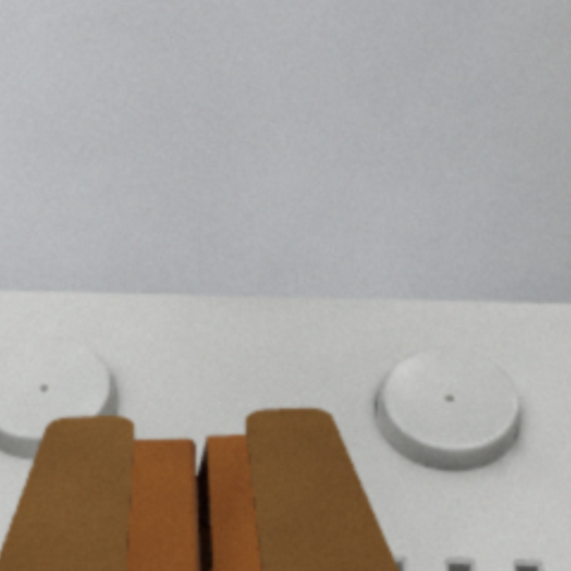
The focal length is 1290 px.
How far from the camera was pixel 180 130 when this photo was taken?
0.215m

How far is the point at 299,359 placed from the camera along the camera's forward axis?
139mm

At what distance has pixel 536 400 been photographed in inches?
5.34

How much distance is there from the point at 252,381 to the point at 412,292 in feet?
0.192

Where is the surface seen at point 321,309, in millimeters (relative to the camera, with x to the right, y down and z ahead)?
(4, 3, 144)

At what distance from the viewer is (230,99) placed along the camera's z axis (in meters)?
0.222

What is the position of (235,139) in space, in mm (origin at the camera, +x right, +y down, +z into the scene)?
(-8, -24, 214)

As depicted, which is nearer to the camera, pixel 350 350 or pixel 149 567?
pixel 149 567

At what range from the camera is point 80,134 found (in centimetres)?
21.4

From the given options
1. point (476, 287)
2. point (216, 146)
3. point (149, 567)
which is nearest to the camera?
point (149, 567)

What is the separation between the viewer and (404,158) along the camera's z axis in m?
0.212

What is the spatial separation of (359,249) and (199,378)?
0.065 metres

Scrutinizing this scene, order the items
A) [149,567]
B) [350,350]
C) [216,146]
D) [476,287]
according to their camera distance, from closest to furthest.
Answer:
[149,567], [350,350], [476,287], [216,146]

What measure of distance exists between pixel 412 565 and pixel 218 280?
0.256 feet

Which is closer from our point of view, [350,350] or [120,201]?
[350,350]

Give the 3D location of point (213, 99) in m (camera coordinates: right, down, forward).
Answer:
(-0.012, -0.032, 0.222)

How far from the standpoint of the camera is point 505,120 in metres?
0.220

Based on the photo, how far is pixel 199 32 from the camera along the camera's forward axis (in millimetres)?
236

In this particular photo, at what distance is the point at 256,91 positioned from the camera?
0.223 metres

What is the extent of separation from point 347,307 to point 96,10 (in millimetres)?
116
